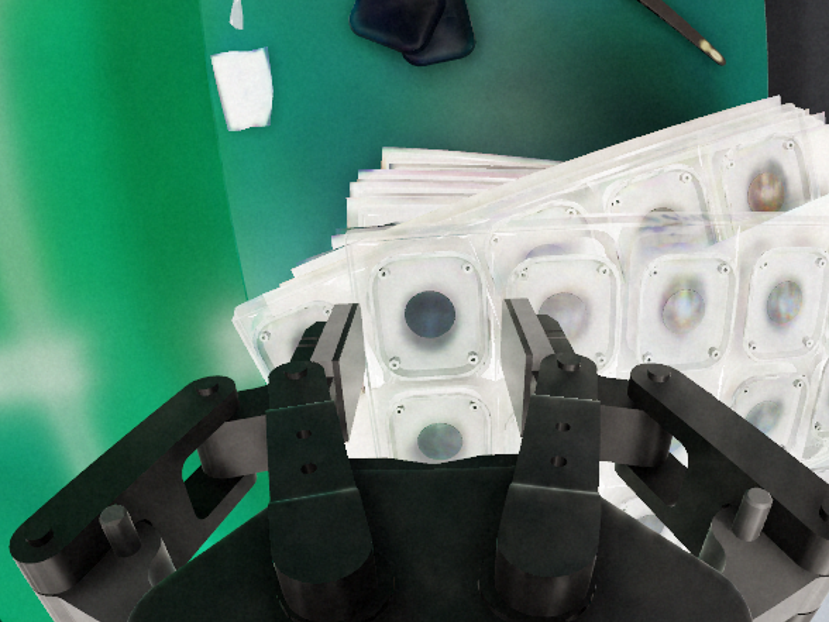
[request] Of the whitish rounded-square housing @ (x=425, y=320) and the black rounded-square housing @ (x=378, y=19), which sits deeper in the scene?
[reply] The black rounded-square housing
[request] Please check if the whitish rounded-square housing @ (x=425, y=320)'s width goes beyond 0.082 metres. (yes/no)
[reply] No
